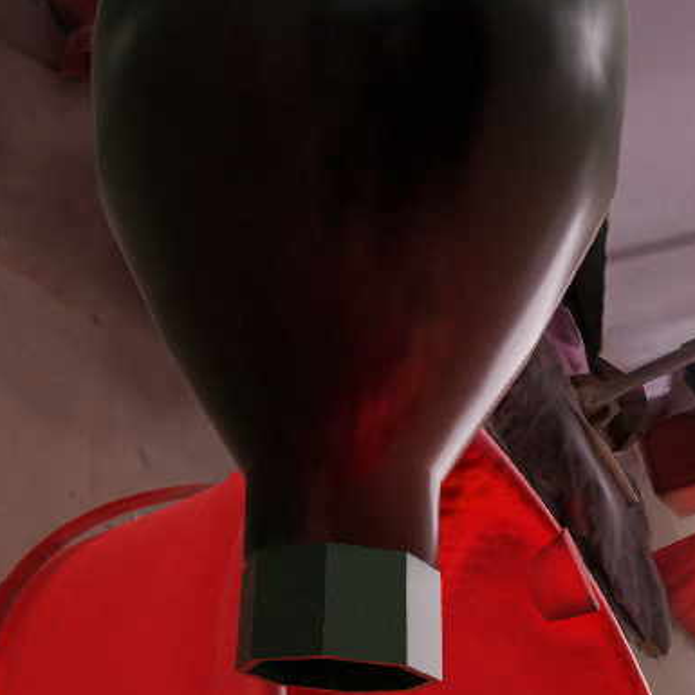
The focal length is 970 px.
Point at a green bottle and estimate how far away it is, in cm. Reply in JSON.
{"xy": [295, 228], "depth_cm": 11.9}
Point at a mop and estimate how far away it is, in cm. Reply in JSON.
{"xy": [596, 488], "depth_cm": 133.4}
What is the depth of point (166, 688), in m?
0.243
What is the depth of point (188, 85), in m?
0.125
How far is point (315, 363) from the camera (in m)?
0.120
